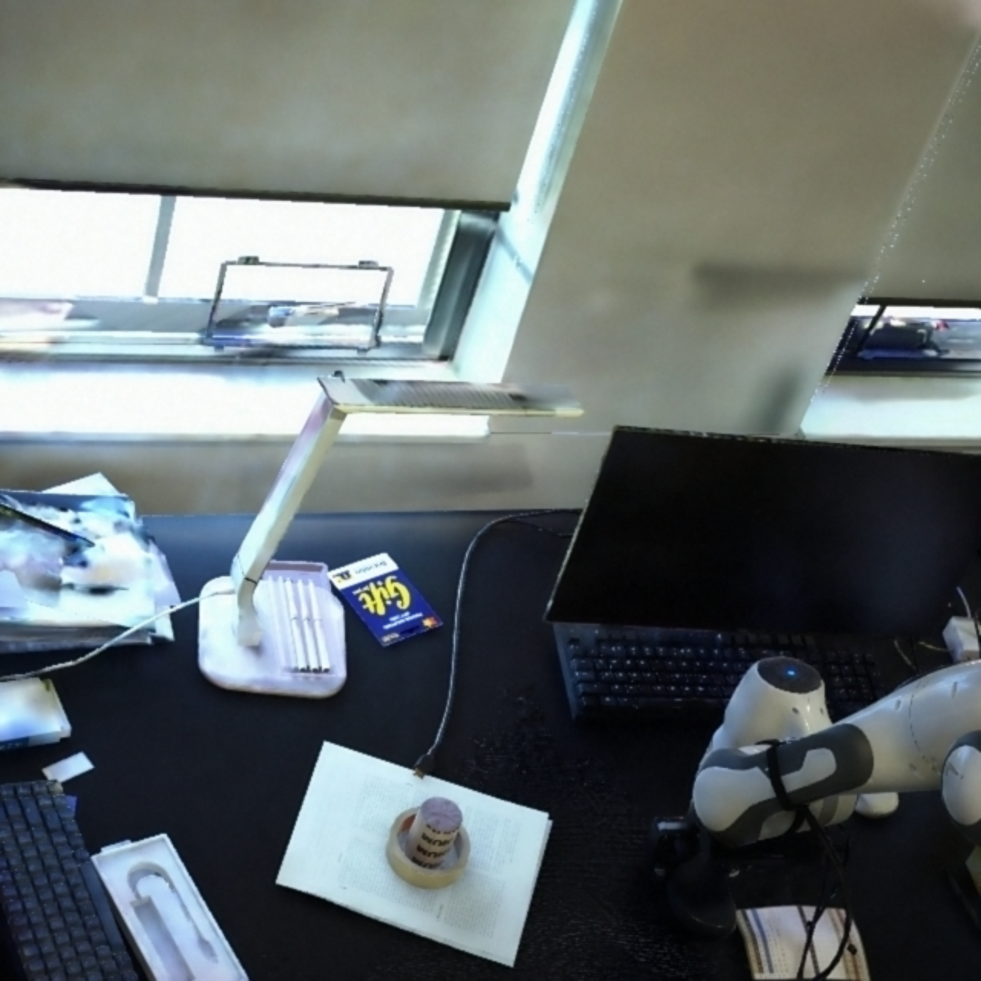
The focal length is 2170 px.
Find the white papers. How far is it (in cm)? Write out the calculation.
Location: (489, 902)
Opposite edges: (299, 813), (533, 891)
Span in the image = sqrt((533 - 299)**2 + (891 - 813)**2) = 247 px
Actual span ~ 28.3 cm
Distance = focal length * actual span / span in the image = 2170 * 28.3 / 247 = 248.6 cm
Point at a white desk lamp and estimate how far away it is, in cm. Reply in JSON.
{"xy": [246, 632], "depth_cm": 262.8}
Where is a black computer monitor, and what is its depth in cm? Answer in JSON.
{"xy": [692, 540], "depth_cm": 263.3}
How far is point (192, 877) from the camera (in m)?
2.40
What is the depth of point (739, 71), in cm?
266.3
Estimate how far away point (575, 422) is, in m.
3.04
